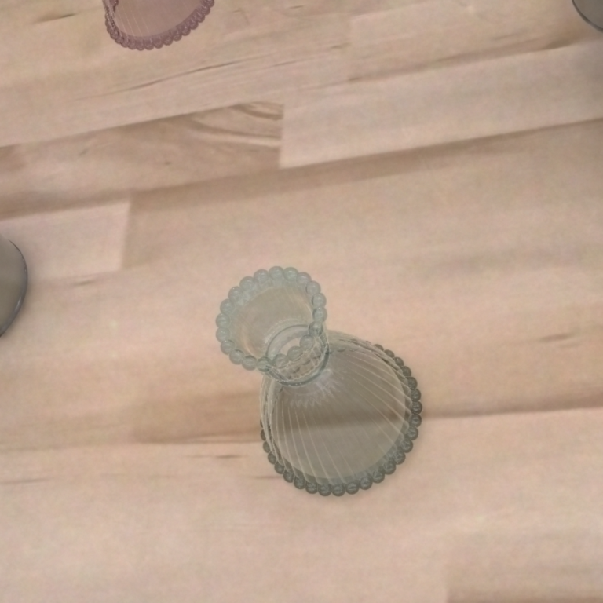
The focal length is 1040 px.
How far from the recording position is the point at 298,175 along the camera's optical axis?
0.50 metres

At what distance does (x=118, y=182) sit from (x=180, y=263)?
0.225 ft

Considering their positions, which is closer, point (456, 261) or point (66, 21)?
point (456, 261)

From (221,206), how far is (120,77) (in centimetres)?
12.0

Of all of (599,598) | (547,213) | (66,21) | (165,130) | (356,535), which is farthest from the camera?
(66,21)

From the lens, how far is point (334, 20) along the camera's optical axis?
1.784ft

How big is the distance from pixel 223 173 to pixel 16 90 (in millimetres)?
159

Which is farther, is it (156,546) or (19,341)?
(19,341)

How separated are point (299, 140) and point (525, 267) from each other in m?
0.14

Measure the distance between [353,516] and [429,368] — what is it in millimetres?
68

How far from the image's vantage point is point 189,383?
462 mm

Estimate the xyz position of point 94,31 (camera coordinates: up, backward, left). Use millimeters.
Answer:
(156, -600, 120)

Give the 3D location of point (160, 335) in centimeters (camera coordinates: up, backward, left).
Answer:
(-1.6, -47.9, 6.5)

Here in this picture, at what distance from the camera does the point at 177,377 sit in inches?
18.32

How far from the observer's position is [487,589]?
1.239 feet

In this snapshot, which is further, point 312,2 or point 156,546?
point 312,2

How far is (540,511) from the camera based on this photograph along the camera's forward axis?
385mm

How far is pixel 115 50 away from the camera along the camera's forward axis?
0.59 m

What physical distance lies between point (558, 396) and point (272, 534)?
12.5 cm

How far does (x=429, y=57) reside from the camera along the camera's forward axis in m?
0.51

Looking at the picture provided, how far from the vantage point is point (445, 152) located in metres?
0.48

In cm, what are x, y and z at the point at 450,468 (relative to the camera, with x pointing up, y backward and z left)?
(-6.5, -40.5, -5.8)

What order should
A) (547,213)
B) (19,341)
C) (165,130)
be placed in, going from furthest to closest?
(165,130) → (19,341) → (547,213)
